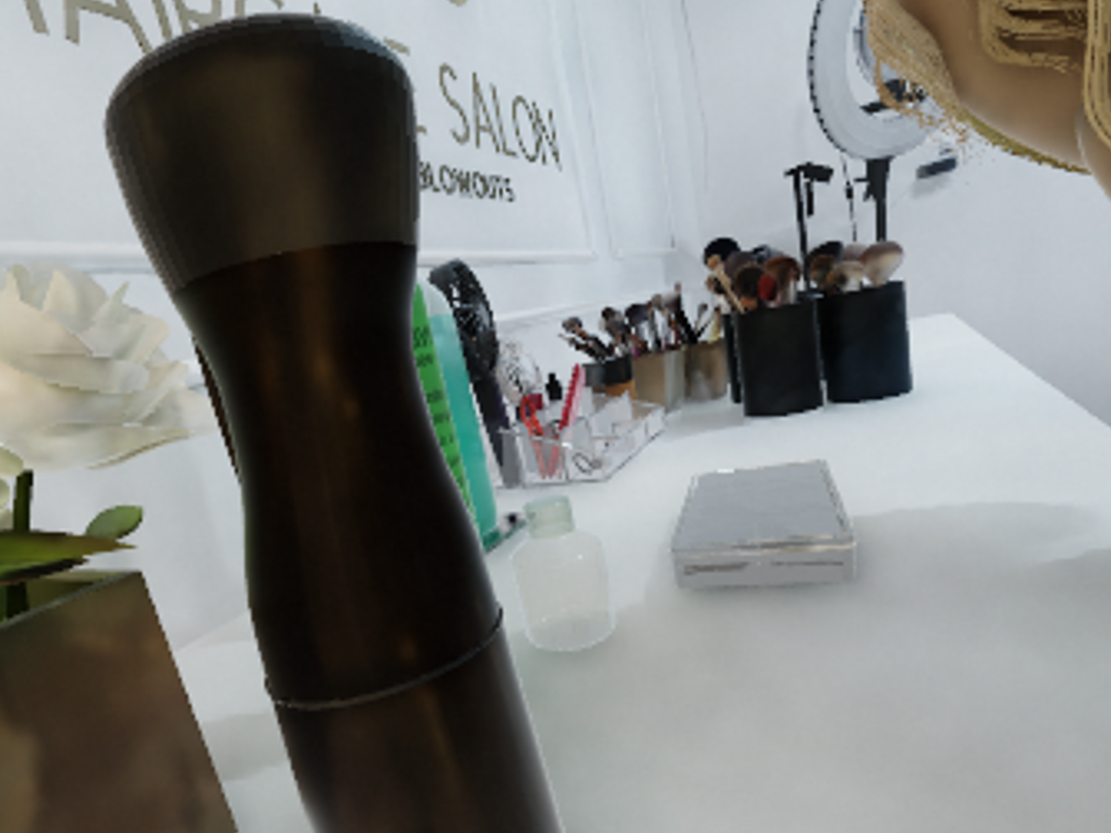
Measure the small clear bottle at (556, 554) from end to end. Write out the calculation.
True size ≈ 6.4 cm
Edge pixels: (545, 495), (575, 647)
Size in pixels = sqrt((575 - 545)^2 + (647 - 495)^2) = 155 px
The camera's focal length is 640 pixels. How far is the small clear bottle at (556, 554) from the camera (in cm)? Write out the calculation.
Depth = focal length * true size / size in pixels = 640 * 6.4 / 155 = 26.4 cm
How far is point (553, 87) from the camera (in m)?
1.146
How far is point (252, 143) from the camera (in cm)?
8.9
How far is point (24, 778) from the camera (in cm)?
15.4
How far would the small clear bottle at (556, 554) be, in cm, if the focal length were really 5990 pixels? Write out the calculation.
Depth = focal length * true size / size in pixels = 5990 * 6.4 / 155 = 247.3 cm
